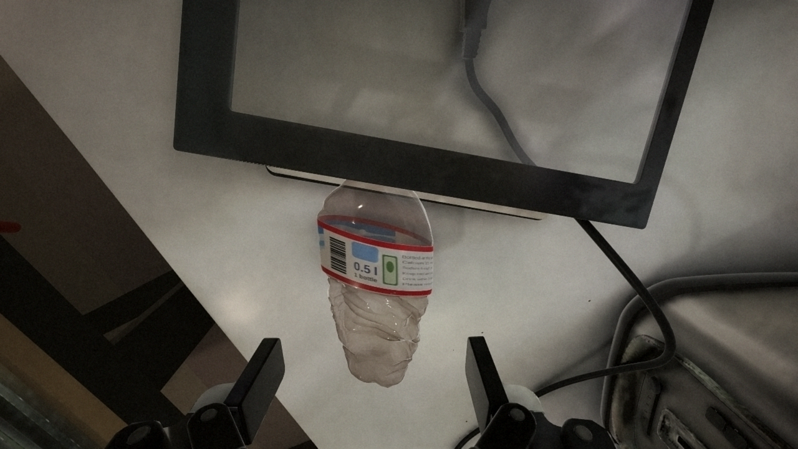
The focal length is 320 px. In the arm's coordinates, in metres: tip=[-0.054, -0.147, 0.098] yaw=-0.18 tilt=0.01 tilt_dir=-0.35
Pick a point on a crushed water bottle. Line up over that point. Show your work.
Crushed water bottle: at (378, 324)
Going straight down, the gripper lands at: (380, 280)
Offset right in the image ≈ -0.003 m
Offset up in the image ≈ -0.036 m
Image right, in the arm's axes = (cos(yaw), sin(yaw)) = (cos(-0.18), sin(-0.18)) = (0.984, -0.179)
Image up, in the arm's axes = (-sin(yaw), cos(yaw)) = (0.179, 0.984)
Move = offset right × image right + offset up × image up = -0.003 × (0.984, -0.179) + (-0.036) × (0.179, 0.984) = (-0.009, -0.035) m
New position = tip + move = (-0.054, -0.147) + (-0.009, -0.035) = (-0.063, -0.182) m
Length of the move = √((-0.009)² + (-0.035)²) = 0.036 m
Already lined up (within 0.02 m)? 0.036 ≥ 0.02, so no
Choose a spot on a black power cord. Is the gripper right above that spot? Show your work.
Black power cord: at (632, 277)
Going straight down, the gripper lands at: (380, 280)
Offset right in the image ≈ 0.154 m
Offset up in the image ≈ 0.011 m
Image right, in the arm's axes = (cos(yaw), sin(yaw)) = (cos(-0.18), sin(-0.18)) = (0.984, -0.179)
Image up, in the arm's axes = (-sin(yaw), cos(yaw)) = (0.179, 0.984)
Move = offset right × image right + offset up × image up = 0.154 × (0.984, -0.179) + 0.011 × (0.179, 0.984) = (0.154, -0.017) m
New position = tip + move = (-0.054, -0.147) + (0.154, -0.017) = (0.100, -0.164) m
Length of the move = √(0.154² + (-0.017)²) = 0.155 m
Lined up (within 0.02 m)? 0.155 ≥ 0.02, so no
